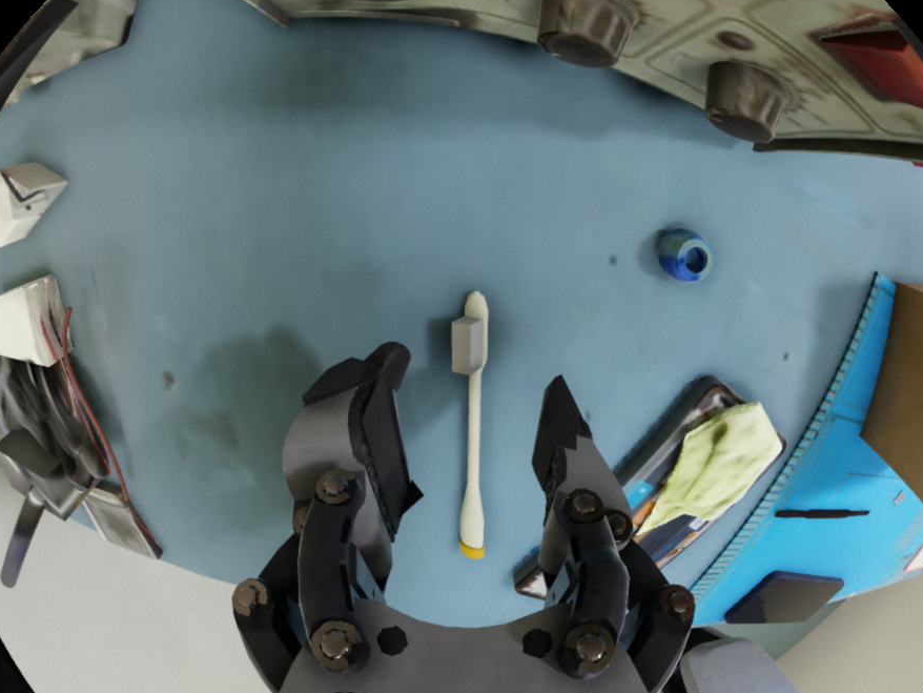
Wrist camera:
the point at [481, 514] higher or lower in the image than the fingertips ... lower
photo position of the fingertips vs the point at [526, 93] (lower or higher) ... lower
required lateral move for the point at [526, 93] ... right
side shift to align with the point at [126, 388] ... left by 7.9 inches
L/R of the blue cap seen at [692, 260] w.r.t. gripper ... right
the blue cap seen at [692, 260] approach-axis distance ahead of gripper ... 1.5 inches
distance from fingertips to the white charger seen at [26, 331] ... 10.2 inches
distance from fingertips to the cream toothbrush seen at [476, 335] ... 1.0 inches
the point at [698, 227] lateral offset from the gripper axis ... right by 3.5 inches
